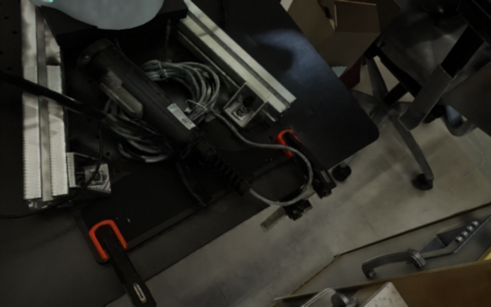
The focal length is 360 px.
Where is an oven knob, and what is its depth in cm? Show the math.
Location: (335, 300)
Edges: (331, 299), (354, 299)
Size in pixels = 354 − 331 = 23 px
Actual size ≈ 4.1 cm
Depth = focal length × actual size ÷ size in pixels = 360 × 4.1 ÷ 23 = 64.2 cm
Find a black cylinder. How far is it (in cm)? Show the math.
Location: (133, 99)
Edges: (86, 48), (244, 194)
Size in pixels = √((244 − 86)² + (194 − 48)²) = 215 px
Actual size ≈ 24.7 cm
Depth = focal length × actual size ÷ size in pixels = 360 × 24.7 ÷ 215 = 41.4 cm
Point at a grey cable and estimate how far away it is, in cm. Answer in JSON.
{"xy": [188, 67], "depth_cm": 48.2}
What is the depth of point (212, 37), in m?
0.514
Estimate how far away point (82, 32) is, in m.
0.426
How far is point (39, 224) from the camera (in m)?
0.385
